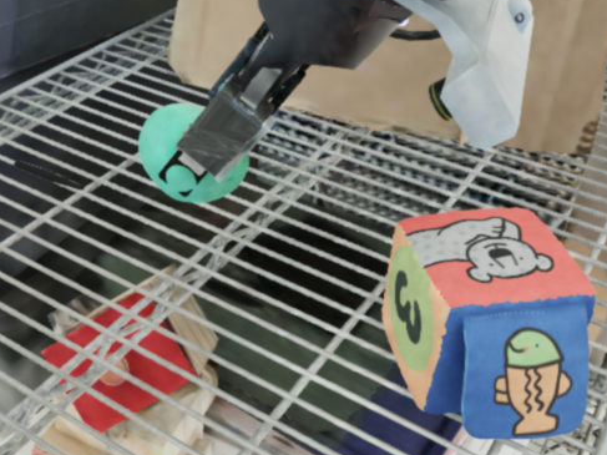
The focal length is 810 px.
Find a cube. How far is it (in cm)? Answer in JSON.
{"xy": [459, 327], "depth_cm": 38.9}
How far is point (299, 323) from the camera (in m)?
0.98
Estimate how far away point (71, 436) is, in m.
0.81
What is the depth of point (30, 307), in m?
1.08
